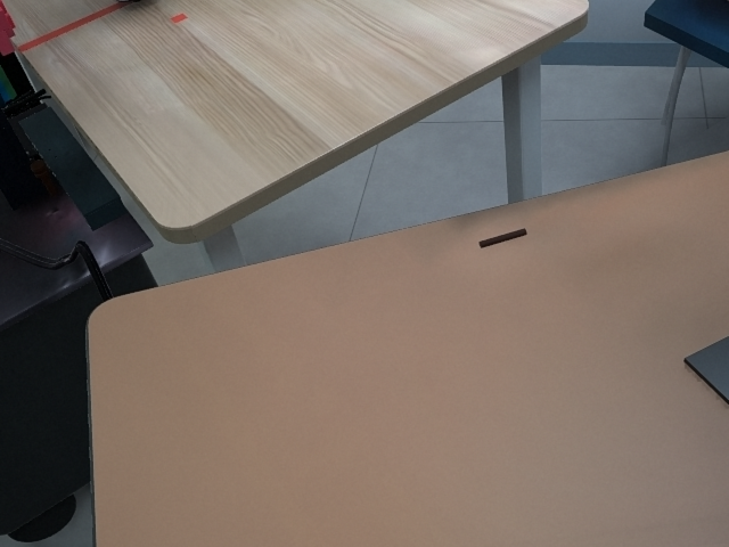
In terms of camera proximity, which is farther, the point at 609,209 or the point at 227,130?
the point at 227,130

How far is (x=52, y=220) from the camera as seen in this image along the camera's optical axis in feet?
4.18

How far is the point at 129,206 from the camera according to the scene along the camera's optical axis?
2.14 meters

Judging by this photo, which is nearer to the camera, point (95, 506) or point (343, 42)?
point (95, 506)

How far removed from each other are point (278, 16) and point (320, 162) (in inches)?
13.11

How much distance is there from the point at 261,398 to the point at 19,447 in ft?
2.64

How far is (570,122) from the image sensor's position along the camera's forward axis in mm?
2083

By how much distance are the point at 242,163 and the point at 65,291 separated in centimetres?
40.0

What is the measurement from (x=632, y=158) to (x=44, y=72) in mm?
1339

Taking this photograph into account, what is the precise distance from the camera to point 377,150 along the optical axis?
213.0 centimetres

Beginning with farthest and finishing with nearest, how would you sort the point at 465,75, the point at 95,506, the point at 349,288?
the point at 465,75, the point at 349,288, the point at 95,506

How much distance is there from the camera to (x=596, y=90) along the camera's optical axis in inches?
84.89

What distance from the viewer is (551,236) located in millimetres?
756

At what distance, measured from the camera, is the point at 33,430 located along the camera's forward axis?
4.282 ft

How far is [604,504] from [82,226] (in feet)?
3.06

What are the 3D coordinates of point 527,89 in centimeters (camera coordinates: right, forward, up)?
(22.4, 113.9, 25.2)

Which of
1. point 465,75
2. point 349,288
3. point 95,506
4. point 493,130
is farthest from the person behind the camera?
point 493,130

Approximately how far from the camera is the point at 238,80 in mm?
1046

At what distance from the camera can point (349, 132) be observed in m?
0.93

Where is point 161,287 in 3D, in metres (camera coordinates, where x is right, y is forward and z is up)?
(-0.190, 0.778, -0.013)

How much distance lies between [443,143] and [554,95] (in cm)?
33.0

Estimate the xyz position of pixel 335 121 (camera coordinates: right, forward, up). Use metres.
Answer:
(-0.033, 0.951, 0.174)
